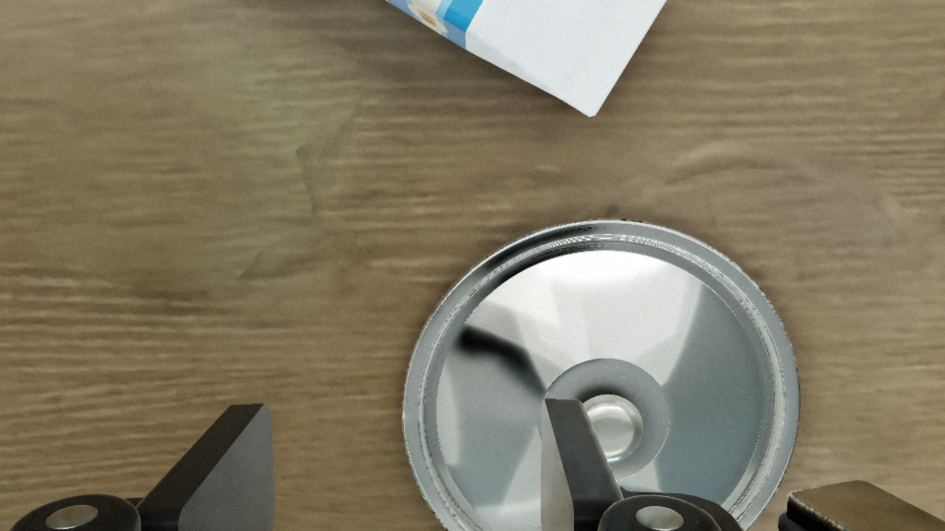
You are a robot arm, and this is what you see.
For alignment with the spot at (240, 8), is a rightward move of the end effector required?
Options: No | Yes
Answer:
No
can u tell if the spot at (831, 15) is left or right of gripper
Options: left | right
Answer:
right
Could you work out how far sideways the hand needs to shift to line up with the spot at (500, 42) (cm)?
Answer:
Right by 1.6 cm.
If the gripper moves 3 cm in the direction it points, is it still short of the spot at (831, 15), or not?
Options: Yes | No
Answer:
Yes
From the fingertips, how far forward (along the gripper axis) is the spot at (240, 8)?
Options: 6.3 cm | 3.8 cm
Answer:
6.3 cm
